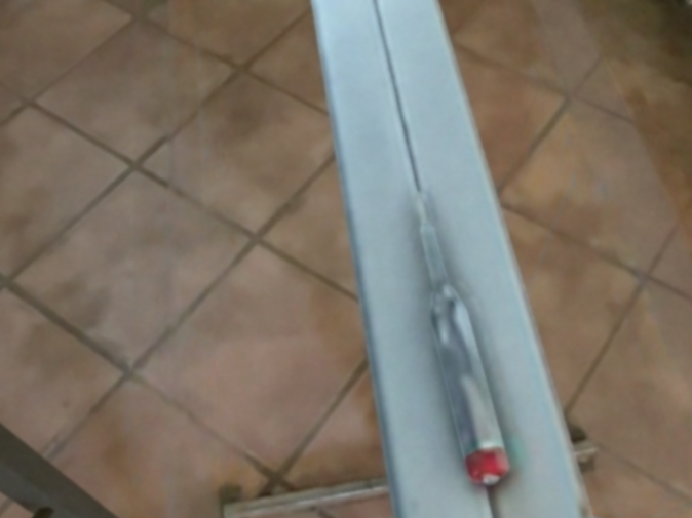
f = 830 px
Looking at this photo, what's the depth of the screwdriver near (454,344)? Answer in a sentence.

The screwdriver near (454,344) sits about 1.0 feet away.

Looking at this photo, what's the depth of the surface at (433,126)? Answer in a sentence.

The surface at (433,126) sits about 1.2 feet away.

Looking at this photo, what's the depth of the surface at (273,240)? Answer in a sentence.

The surface at (273,240) sits about 4.9 feet away.

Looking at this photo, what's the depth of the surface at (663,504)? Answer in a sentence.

The surface at (663,504) sits about 3.8 feet away.

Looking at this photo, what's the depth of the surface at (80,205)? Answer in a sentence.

The surface at (80,205) sits about 5.3 feet away.

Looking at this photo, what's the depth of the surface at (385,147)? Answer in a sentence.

The surface at (385,147) sits about 1.2 feet away.

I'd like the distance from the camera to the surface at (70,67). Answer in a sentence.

The camera is 5.9 feet from the surface at (70,67).

